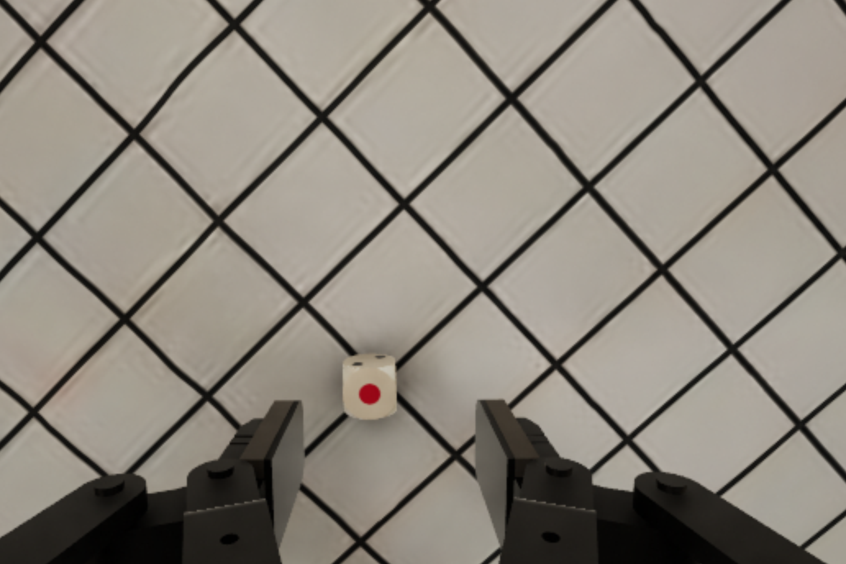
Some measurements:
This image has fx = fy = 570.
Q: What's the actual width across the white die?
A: about 1.7 centimetres
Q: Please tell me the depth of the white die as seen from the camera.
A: about 17.6 centimetres
